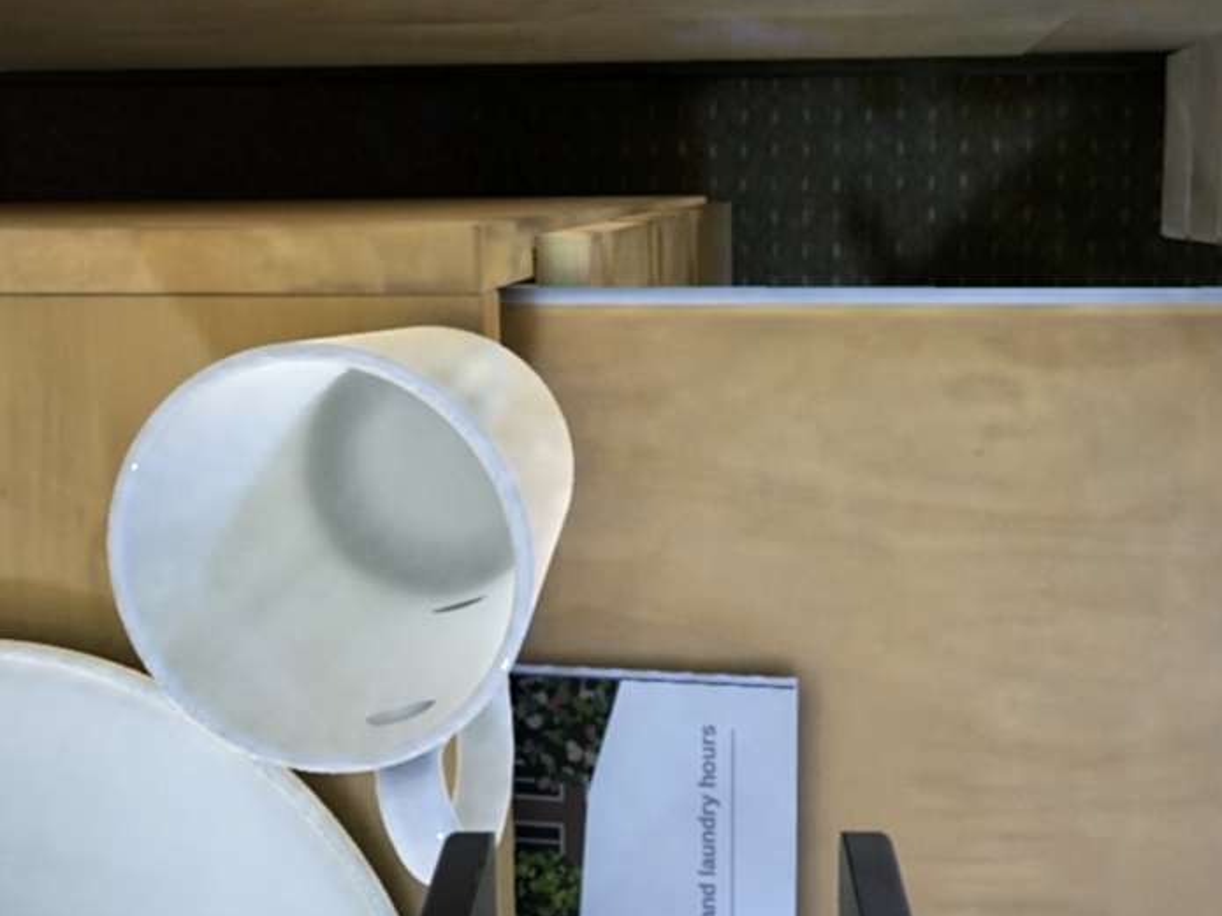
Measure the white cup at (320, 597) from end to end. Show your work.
Physical span ≈ 9.5 cm
Opposite edges: (287, 766), (374, 332)
Apparent span = √((374 − 287)² + (766 − 332)²) = 443 px
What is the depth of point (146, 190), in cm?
115.9
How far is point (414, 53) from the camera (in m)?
0.911
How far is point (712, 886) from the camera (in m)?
0.411
